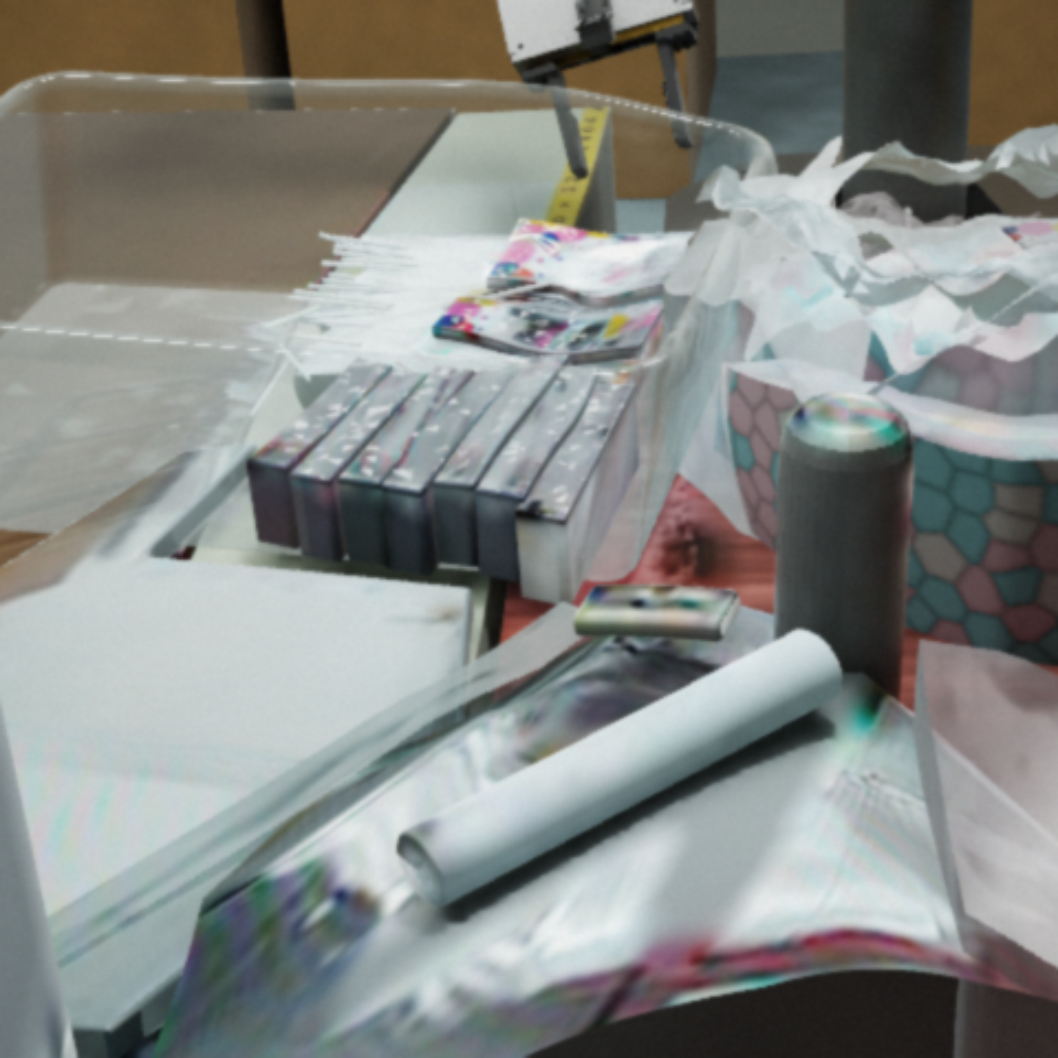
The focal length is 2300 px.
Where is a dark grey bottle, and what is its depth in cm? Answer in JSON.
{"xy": [867, 536], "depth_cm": 111.8}
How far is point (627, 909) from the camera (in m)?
0.991
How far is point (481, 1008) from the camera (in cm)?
94.7
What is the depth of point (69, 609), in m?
1.381
